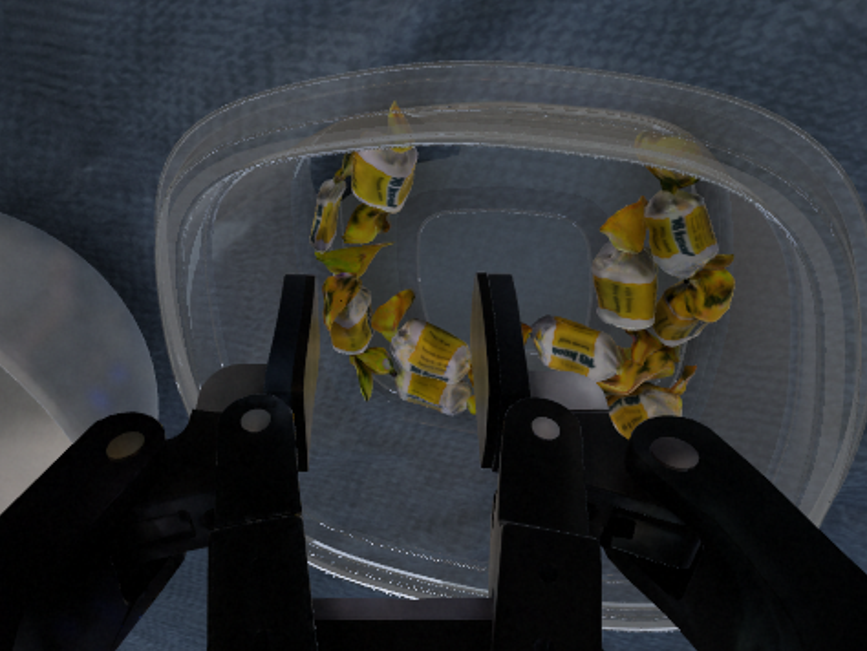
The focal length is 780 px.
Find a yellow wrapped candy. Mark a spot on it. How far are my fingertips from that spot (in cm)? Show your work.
Where the fingertips would meet: at (393, 303), depth ≈ 16.6 cm
Yellow wrapped candy: at (377, 187), depth ≈ 22.2 cm
Ahead = object depth − fingertip depth = 22.2 − 16.6 = 5.6 cm
Right of the fingertips ≈ -0.3 cm
Down from the fingertips ≈ -2.8 cm
Straight-line distance = √(ahead² + right² + down²) = √(5.6² + (-0.3)² + (-2.8)²) = 6.3 cm
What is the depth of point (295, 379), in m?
0.132
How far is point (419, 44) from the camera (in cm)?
20.7
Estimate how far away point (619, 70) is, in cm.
20.3
